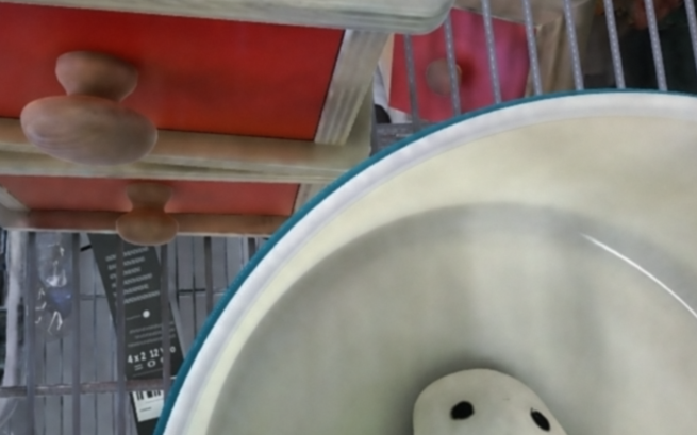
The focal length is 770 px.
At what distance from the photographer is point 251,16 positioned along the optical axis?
5.57 inches

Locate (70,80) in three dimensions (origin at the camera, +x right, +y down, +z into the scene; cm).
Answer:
(-6.6, -3.3, 17.8)

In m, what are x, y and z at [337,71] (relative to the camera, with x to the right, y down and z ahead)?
(-0.003, -0.034, 0.184)

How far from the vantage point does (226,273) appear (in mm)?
931

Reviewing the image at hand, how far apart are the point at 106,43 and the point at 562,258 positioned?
109 millimetres

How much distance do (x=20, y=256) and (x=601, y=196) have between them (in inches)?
28.77

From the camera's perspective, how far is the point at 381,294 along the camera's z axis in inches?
6.09

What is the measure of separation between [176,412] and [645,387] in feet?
0.342

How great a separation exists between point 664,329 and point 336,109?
0.311ft

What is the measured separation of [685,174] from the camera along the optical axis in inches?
4.97

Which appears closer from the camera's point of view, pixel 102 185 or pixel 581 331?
pixel 581 331

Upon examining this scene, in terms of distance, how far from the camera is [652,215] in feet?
0.480

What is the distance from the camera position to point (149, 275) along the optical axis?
0.798 meters

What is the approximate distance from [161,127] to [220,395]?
11.0cm

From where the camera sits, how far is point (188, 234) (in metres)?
0.341

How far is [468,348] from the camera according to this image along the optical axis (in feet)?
0.509

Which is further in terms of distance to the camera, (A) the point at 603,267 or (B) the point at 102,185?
(B) the point at 102,185

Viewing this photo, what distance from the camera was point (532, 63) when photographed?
38.7 cm

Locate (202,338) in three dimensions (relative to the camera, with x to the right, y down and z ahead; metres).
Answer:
(-0.018, 0.015, 0.094)

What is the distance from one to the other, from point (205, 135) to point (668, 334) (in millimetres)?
136
